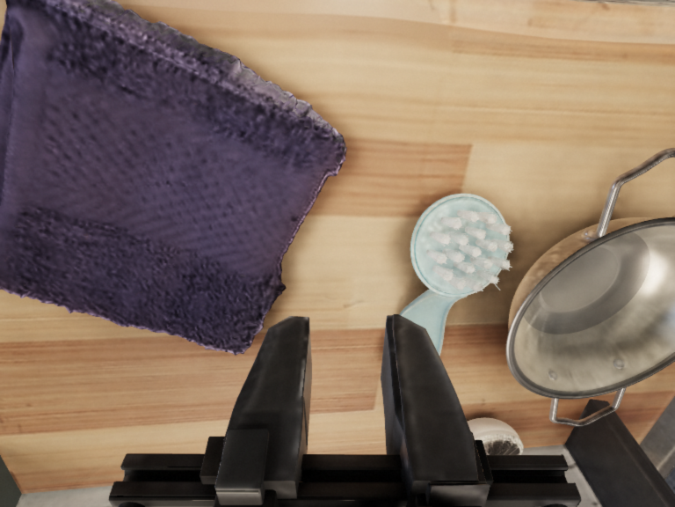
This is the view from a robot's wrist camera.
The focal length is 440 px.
farther from camera: point (54,78) than the silver metal wok @ (591,348)?
A) Yes
B) No
B) No
farther from camera: point (563,461) than the light blue brush @ (476,233)?
A) Yes
B) No
B) No
farther from camera: point (344,231) than point (119,172)?
A) Yes
B) No
A) Yes
farther from camera: point (85,157) than point (424,399)?
A) No
B) Yes
B) Yes
What's the z-distance of point (141,210) from the camera?
A) 0.152 m
B) 0.330 m
A) 0.152 m
